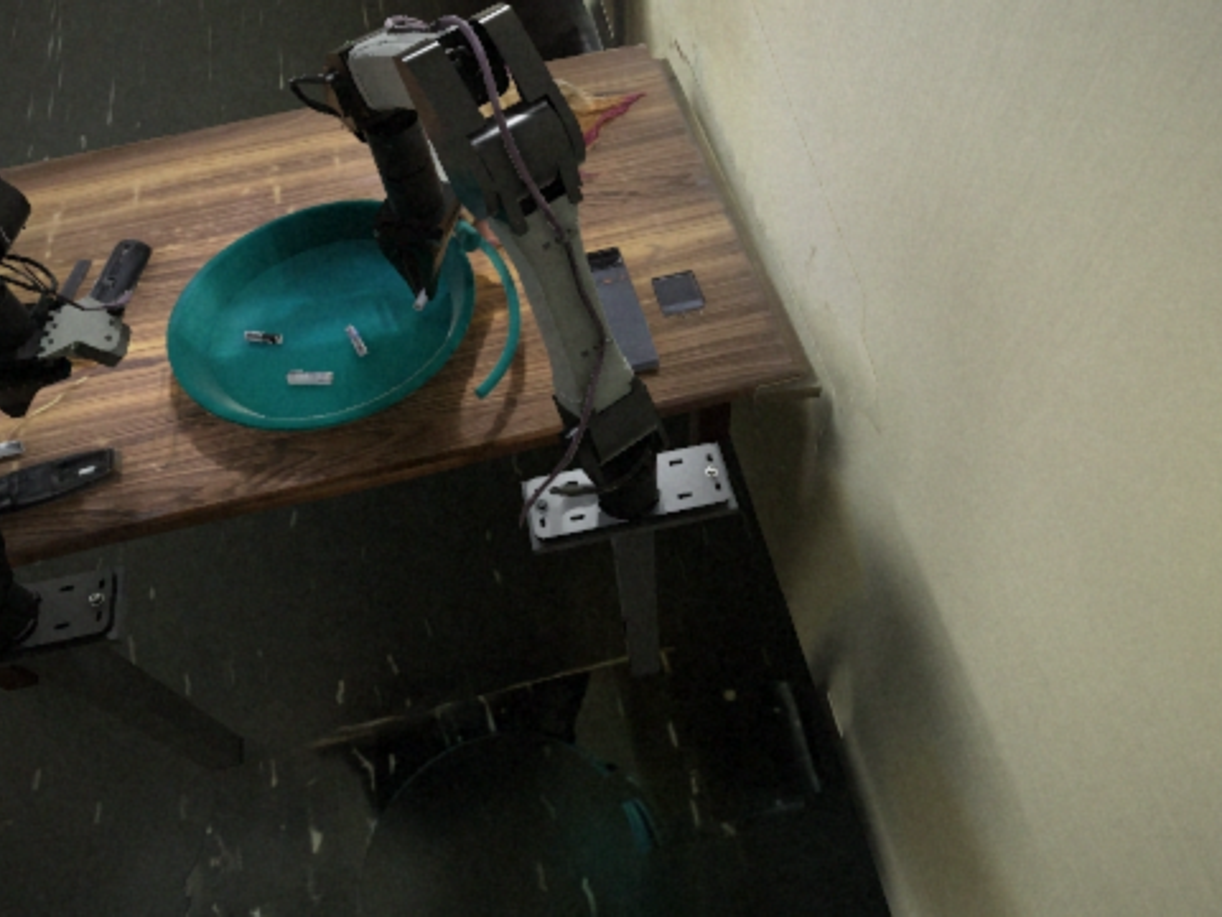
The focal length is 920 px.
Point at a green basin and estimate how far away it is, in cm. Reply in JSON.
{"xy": [301, 299], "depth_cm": 112.5}
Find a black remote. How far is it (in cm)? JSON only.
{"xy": [19, 490], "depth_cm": 99.2}
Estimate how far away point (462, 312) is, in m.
1.040
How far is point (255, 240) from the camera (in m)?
1.142
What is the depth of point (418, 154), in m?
0.902
